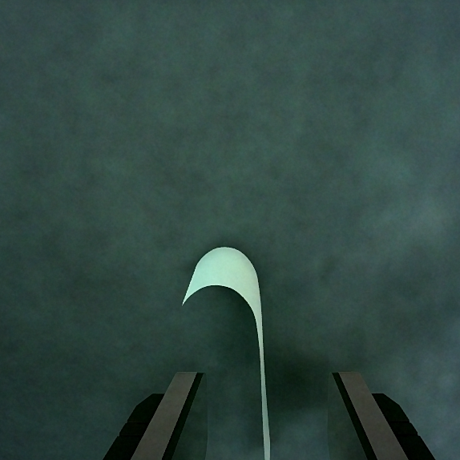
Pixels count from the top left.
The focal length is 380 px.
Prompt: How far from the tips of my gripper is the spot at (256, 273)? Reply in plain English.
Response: About 3.5 cm from the spot at (256, 273).

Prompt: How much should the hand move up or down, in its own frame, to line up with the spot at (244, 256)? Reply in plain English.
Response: That's 3.8 cm up, gripper frame.

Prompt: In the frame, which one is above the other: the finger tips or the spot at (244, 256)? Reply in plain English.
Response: The spot at (244, 256) appears above the finger tips in the frame.

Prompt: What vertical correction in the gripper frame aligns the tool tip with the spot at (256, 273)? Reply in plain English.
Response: Shift 3.4 cm up.

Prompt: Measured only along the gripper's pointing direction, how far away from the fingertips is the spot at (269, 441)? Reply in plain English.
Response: The spot at (269, 441) is 2.2 cm ahead.

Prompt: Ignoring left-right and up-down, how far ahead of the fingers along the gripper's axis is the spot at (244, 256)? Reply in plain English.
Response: It's 0.6 cm.

